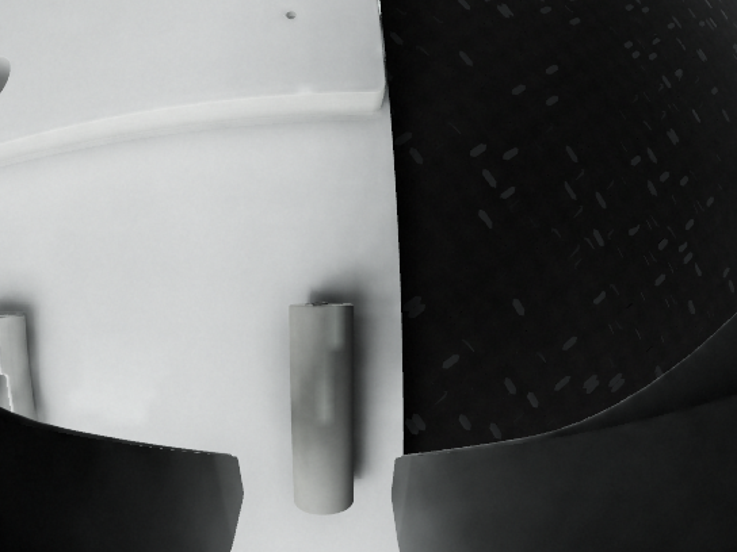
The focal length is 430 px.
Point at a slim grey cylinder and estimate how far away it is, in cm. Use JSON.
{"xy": [323, 472], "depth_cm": 9.2}
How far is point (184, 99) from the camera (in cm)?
9.3
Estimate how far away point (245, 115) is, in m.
0.103
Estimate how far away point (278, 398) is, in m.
0.107
